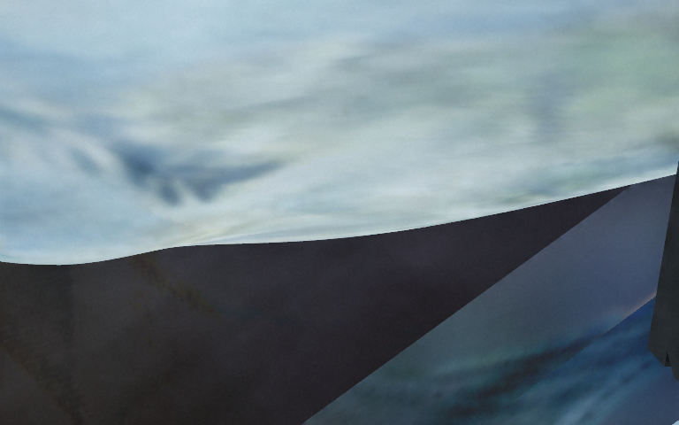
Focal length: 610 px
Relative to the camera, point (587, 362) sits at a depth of 0.113 meters.
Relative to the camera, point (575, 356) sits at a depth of 0.113 meters.
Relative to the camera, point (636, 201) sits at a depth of 0.119 meters.
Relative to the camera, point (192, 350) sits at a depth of 0.153 meters.
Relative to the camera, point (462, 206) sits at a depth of 0.087 meters.
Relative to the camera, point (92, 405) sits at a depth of 0.152 meters.
